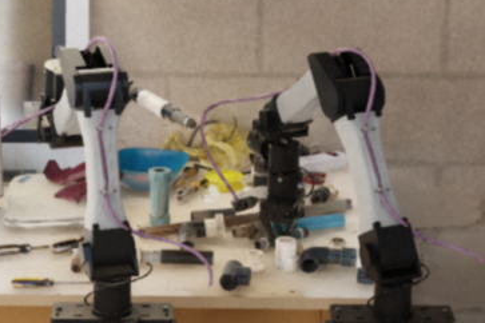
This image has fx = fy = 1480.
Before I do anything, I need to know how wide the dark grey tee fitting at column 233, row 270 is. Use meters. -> 0.05
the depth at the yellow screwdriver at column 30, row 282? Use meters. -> 2.62
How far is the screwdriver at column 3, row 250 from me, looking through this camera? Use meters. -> 2.76
